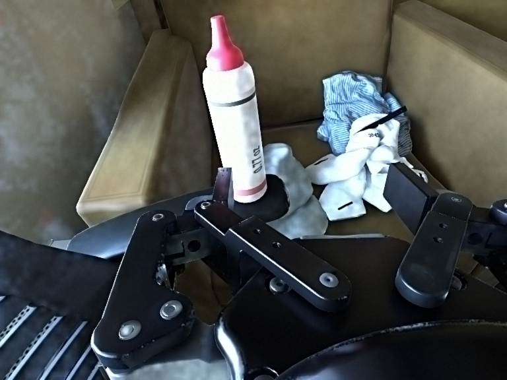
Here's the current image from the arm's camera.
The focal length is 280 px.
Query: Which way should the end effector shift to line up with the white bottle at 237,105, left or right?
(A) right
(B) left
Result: (B) left
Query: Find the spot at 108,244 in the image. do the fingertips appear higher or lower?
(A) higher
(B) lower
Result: (A) higher
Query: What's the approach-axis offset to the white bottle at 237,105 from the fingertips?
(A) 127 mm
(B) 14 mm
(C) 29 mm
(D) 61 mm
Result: (D) 61 mm
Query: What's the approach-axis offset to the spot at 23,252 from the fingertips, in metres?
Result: 0.017 m.
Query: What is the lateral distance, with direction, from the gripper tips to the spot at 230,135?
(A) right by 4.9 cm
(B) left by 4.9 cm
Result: (B) left by 4.9 cm
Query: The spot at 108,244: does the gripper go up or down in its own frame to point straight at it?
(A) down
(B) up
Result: (A) down
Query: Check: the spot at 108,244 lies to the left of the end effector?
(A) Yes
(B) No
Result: (A) Yes
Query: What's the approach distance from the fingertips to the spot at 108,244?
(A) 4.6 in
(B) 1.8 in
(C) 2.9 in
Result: (C) 2.9 in
